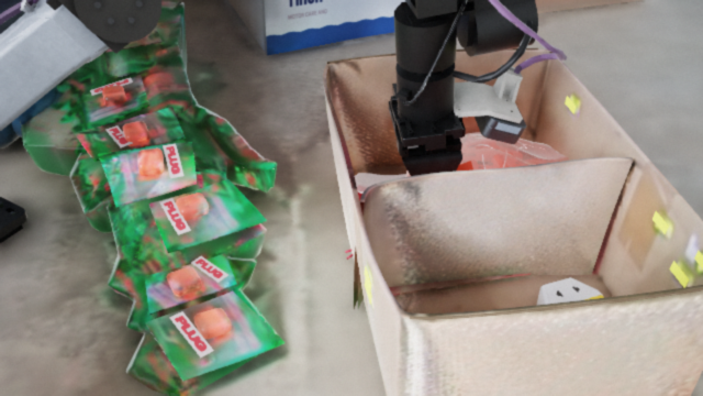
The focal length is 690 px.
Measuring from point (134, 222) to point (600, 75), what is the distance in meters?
0.73

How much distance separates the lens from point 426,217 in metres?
0.62

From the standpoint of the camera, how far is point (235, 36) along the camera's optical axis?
43.88 inches

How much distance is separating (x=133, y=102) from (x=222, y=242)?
0.665 feet

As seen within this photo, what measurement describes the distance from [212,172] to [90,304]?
180mm

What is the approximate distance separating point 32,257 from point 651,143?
75.9 centimetres

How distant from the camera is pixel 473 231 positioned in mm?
644

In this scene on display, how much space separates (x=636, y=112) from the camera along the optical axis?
3.156 ft

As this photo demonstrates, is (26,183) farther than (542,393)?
Yes

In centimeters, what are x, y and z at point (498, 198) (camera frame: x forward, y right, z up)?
(62.2, 13.3, -0.1)

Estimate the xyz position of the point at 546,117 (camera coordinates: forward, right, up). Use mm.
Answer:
(787, 224, 93)

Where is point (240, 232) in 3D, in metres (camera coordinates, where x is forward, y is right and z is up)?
(0.671, -0.109, -0.034)

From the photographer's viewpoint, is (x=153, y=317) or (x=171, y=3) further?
(x=171, y=3)

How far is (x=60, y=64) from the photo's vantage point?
0.56m

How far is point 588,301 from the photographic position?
18.22 inches

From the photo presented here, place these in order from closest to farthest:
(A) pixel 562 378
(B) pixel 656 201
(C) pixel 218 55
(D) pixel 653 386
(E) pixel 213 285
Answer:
(A) pixel 562 378 < (D) pixel 653 386 < (B) pixel 656 201 < (E) pixel 213 285 < (C) pixel 218 55

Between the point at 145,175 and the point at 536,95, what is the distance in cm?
44.5

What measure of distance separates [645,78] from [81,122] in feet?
2.64

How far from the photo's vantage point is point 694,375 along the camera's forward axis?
55.1 cm

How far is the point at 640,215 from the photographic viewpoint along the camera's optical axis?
60.9 cm

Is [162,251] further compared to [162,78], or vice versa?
[162,78]

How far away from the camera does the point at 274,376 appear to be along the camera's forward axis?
0.59m

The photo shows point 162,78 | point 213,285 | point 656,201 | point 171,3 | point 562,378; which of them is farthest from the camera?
point 171,3
